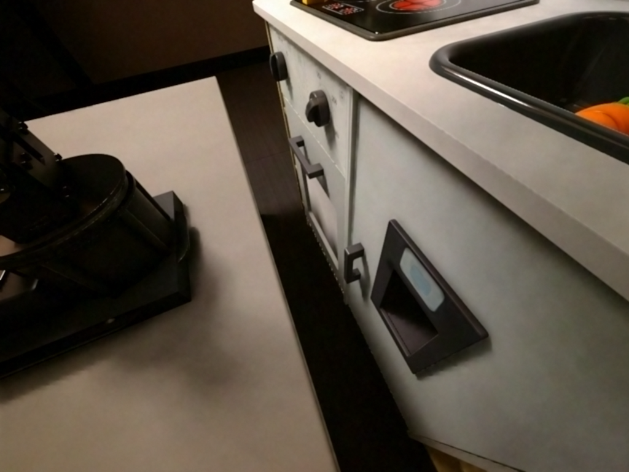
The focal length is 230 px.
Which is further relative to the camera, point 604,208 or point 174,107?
point 174,107

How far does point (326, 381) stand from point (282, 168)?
0.82m

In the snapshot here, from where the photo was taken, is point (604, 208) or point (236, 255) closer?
point (604, 208)

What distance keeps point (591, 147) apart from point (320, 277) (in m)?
0.62

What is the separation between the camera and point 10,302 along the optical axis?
0.509 ft

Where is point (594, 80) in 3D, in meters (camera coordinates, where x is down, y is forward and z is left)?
(-0.132, 0.194, -0.238)

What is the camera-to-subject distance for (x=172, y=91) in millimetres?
503

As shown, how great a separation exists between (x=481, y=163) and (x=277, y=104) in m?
1.57

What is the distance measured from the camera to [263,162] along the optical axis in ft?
3.49

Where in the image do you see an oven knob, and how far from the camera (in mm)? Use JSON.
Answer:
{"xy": [314, 108], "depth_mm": 263}

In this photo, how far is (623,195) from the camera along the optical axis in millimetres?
79

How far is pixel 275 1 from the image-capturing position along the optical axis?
0.39 metres

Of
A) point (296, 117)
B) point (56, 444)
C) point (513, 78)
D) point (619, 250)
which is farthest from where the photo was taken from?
point (296, 117)

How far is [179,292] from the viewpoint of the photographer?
0.602ft

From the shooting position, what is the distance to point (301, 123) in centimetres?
41.0

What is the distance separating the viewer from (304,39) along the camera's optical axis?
0.24 m

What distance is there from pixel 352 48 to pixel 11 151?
24.1 cm

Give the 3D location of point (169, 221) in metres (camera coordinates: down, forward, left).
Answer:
(-0.015, 0.230, 0.145)
